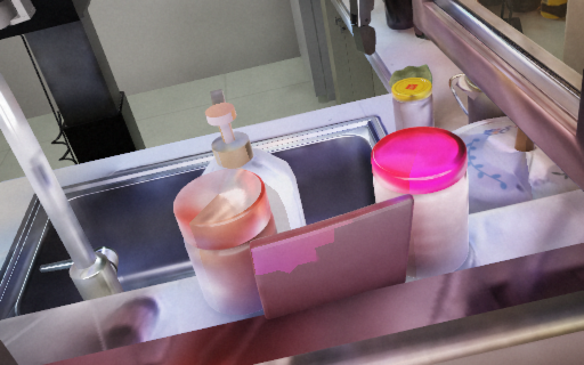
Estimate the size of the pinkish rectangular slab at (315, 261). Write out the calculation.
True size ≈ 12.5 cm
Edges: (255, 278), (410, 236)
Size in pixels = √((410 − 255)² + (278 − 236)²) = 161 px
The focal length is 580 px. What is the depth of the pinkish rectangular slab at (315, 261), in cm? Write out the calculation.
Depth = focal length × true size ÷ size in pixels = 580 × 12.5 ÷ 161 = 45.0 cm
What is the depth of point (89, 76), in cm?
129.9
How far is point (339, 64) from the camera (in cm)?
223.3
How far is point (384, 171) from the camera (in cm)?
46.0
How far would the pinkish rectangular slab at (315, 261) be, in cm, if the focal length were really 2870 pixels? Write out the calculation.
Depth = focal length × true size ÷ size in pixels = 2870 × 12.5 ÷ 161 = 222.8 cm
